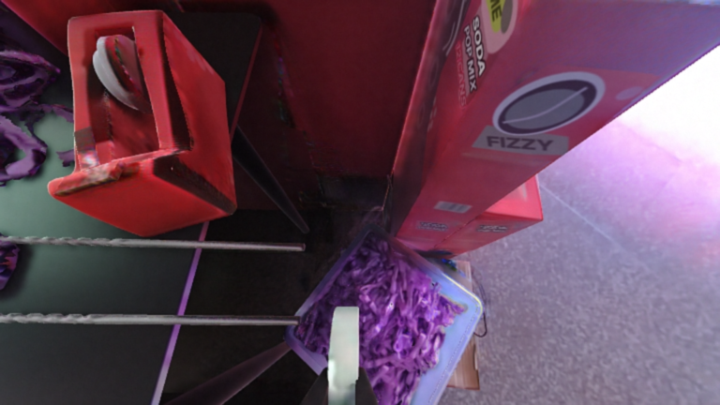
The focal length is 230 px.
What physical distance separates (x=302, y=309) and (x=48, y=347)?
1.157ft

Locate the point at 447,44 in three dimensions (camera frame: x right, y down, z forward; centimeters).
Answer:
(9.0, -16.2, 23.4)

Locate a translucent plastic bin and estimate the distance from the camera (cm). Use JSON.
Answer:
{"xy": [460, 328], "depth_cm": 46.2}

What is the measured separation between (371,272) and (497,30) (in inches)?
17.91

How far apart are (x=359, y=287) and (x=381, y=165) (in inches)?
12.14

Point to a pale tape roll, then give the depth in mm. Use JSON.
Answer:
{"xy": [349, 321], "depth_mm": 93}

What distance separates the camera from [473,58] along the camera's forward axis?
0.165 m

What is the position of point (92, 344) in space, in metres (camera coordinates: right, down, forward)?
(-0.162, 0.086, 0.139)

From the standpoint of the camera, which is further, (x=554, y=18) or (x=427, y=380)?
(x=427, y=380)

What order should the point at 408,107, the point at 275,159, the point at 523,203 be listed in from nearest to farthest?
the point at 523,203 < the point at 408,107 < the point at 275,159

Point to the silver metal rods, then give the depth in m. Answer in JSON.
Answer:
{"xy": [245, 321], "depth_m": 0.139}

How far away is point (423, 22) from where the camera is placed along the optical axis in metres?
0.292

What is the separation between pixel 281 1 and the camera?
27.2 centimetres

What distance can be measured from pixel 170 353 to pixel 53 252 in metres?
0.114

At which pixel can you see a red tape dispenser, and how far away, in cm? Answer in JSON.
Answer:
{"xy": [187, 137], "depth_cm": 14.0}

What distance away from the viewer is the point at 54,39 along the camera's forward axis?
0.696 ft

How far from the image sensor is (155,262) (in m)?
0.158

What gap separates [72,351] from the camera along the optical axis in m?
0.137

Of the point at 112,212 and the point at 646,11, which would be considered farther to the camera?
the point at 112,212

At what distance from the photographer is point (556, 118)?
0.164 metres

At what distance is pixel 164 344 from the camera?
0.455ft
